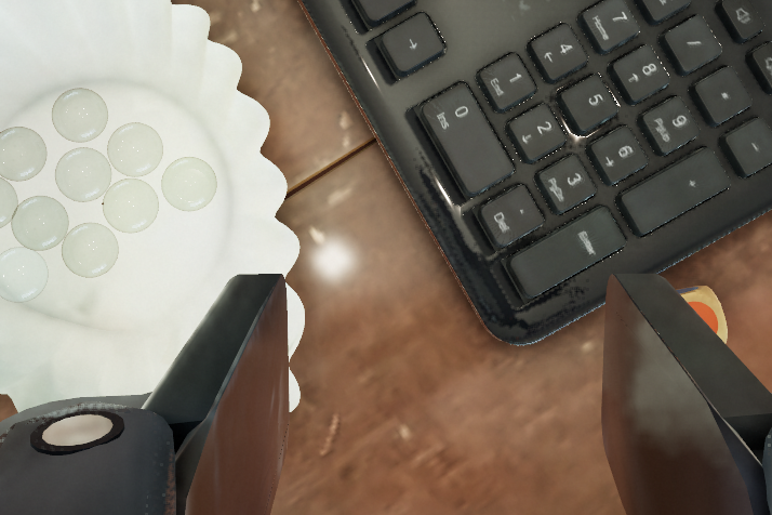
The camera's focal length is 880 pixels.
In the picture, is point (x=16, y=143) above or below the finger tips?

above

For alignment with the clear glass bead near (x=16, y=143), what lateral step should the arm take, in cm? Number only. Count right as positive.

-13.3

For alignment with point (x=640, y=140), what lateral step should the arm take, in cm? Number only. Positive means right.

+6.9

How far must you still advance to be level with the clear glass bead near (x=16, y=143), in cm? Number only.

18.5

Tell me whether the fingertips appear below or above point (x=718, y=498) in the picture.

above

